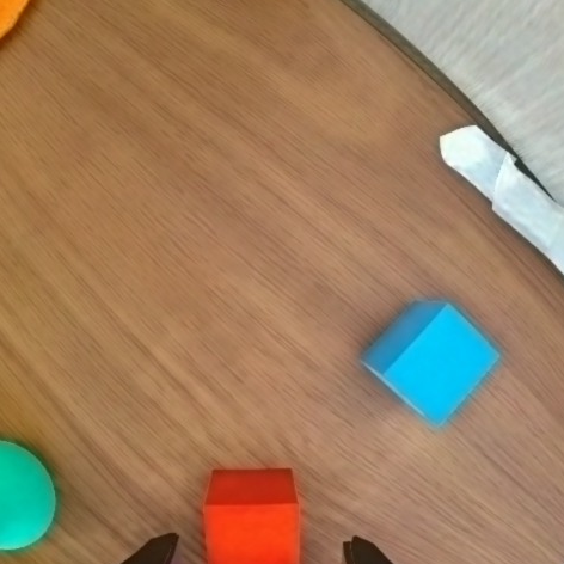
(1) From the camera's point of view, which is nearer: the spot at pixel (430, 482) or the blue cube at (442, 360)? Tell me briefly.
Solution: That's the blue cube at (442, 360).
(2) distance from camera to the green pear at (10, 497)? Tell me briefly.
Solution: 11.6cm or so.
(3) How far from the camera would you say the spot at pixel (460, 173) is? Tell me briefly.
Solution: Looks like 15.6cm.
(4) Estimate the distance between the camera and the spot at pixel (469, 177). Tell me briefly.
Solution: About 15.6cm from the camera.
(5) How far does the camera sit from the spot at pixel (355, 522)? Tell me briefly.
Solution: The depth is 15.4cm.
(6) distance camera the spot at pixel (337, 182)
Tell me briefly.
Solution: Roughly 15.5cm from the viewpoint.
